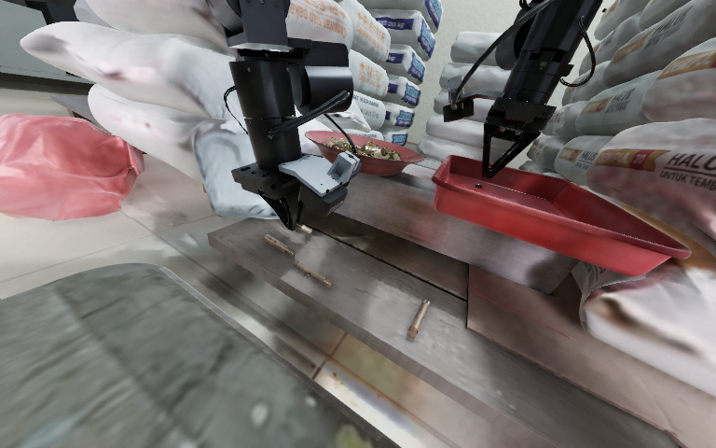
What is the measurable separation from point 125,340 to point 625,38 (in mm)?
1281

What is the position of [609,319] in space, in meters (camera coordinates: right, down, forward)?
(0.275, 0.105, 0.232)

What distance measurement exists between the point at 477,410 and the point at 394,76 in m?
1.297

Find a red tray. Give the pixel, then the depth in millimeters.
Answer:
[612,228], 282 millimeters

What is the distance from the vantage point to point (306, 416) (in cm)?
7.8

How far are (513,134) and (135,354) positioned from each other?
1.357 ft

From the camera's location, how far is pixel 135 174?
0.537 metres

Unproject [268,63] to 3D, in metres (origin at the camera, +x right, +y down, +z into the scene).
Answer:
(-0.084, -0.151, 0.198)

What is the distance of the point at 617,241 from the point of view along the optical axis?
0.206m

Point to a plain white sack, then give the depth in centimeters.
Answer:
[182, 82], 34.9 centimeters

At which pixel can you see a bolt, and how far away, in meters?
(414, 329), 0.229 meters

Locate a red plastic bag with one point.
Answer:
(39, 184)

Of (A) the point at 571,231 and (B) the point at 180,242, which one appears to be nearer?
(A) the point at 571,231

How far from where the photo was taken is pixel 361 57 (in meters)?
0.745

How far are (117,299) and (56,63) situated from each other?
791 mm

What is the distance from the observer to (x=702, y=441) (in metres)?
0.190

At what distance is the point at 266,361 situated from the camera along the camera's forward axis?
93 millimetres

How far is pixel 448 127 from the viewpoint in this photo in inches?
47.80

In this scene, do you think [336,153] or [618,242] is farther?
[336,153]

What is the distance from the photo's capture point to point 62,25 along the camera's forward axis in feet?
1.470

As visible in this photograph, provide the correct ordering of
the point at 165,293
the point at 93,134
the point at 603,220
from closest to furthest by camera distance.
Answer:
1. the point at 165,293
2. the point at 603,220
3. the point at 93,134
